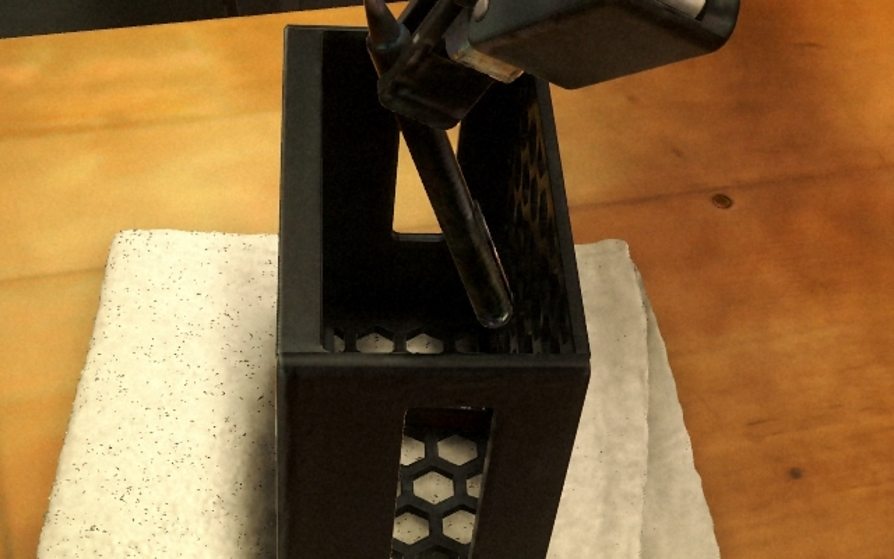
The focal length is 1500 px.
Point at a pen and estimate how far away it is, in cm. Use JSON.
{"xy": [426, 141], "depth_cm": 37.8}
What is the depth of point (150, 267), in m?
0.546
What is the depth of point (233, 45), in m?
0.662
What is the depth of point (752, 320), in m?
0.578
